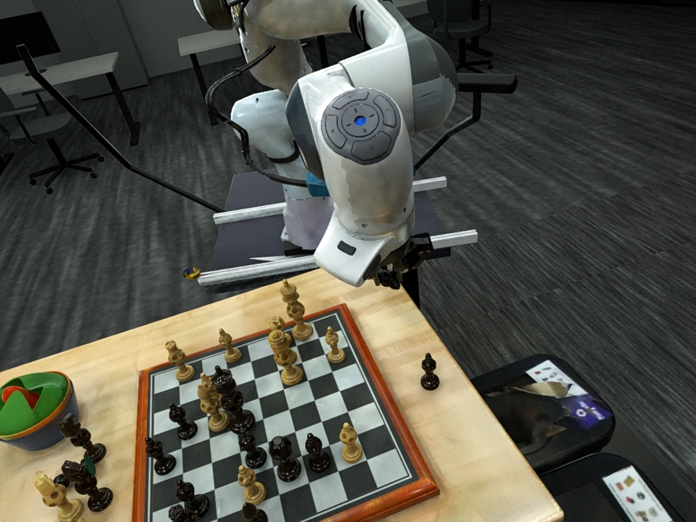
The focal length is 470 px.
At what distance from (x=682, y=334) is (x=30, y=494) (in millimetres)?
2207

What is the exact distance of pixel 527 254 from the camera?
2.464 meters

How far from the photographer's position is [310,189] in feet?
1.958

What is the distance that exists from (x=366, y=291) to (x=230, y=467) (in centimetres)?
40.4

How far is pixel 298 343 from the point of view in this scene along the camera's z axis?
800 millimetres

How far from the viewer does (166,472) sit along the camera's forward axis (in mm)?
639

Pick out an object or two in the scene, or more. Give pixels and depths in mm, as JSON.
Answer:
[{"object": "black bin", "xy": [614, 475], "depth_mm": 1015}]

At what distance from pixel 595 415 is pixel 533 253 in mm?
1439

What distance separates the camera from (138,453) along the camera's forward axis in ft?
2.211

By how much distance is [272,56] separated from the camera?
884mm

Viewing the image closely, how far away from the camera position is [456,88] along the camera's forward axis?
494 mm

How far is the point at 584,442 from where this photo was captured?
108.7cm

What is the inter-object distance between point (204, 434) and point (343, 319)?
290 mm

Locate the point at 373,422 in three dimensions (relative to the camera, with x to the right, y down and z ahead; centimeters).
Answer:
(3.6, 22.5, 65.9)

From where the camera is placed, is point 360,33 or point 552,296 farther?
point 552,296

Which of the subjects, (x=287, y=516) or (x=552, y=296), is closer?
(x=287, y=516)

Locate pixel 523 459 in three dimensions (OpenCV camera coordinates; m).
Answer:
(0.226, 0.255, 0.608)

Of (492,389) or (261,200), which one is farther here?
(261,200)
